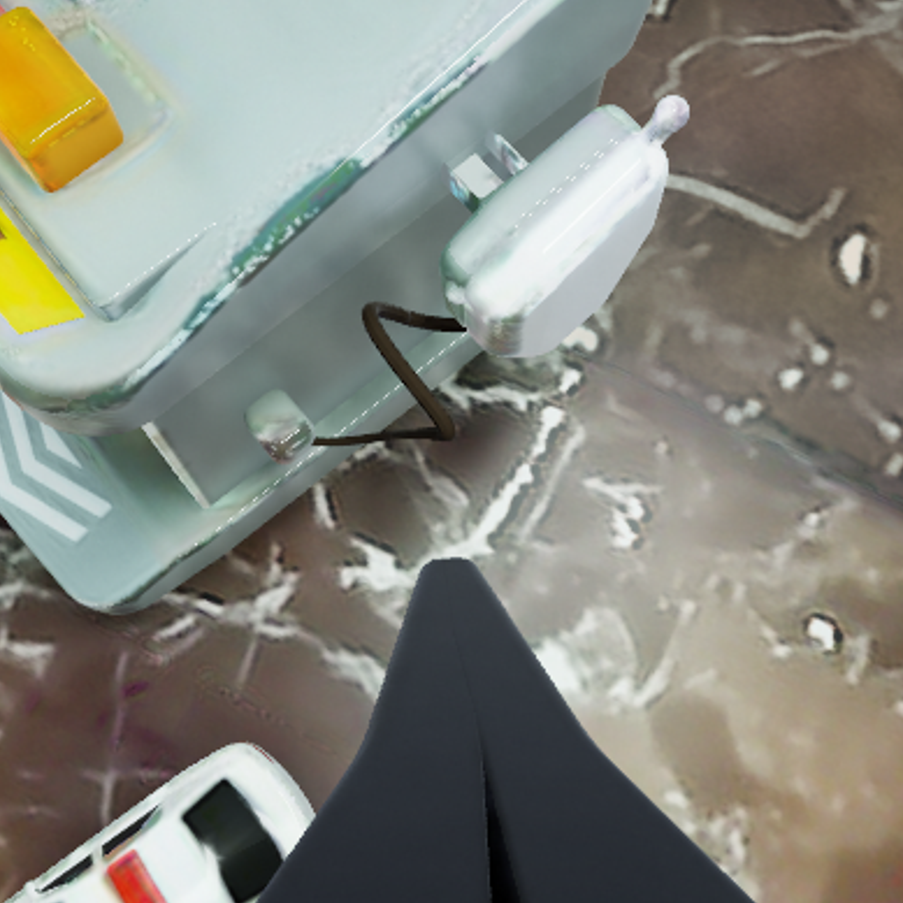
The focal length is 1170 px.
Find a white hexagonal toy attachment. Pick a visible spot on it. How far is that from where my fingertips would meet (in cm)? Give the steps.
Where the fingertips would meet: pixel (446, 605), depth ≈ 11.2 cm
White hexagonal toy attachment: pixel (579, 189), depth ≈ 20.8 cm
Forward = object depth - fingertip depth = 20.8 - 11.2 = 9.6 cm
Right of the fingertips ≈ 2.9 cm
Down from the fingertips ≈ -5.5 cm
Distance = √(forward² + right² + down²) = √(9.6² + 2.9² + (-5.5)²) = 11.4 cm
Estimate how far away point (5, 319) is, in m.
0.207
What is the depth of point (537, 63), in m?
0.216
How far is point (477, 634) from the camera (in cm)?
9.1
